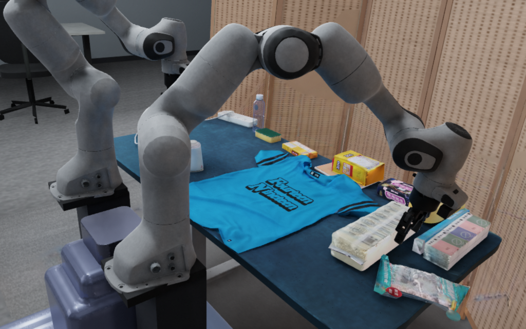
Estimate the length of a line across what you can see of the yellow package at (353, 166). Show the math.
Physical span ≈ 19.7 cm
Edges: (333, 158), (383, 178)
Span in the image = √((383 - 333)² + (178 - 158)²) = 54 px
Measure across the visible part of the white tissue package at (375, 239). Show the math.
Physical span ≈ 12.2 cm
Edges: (363, 216), (383, 254)
Span in the image = √((383 - 363)² + (254 - 216)²) = 43 px
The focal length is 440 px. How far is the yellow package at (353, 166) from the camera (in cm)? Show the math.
Distance = focal length · physical span / span in the image = 440 · 19.7 / 54 = 160.5 cm
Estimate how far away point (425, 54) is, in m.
2.134
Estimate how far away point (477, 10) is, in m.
1.851
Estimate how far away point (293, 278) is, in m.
1.101
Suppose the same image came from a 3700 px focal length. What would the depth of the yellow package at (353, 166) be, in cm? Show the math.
Distance = focal length · physical span / span in the image = 3700 · 19.7 / 54 = 1349.8 cm
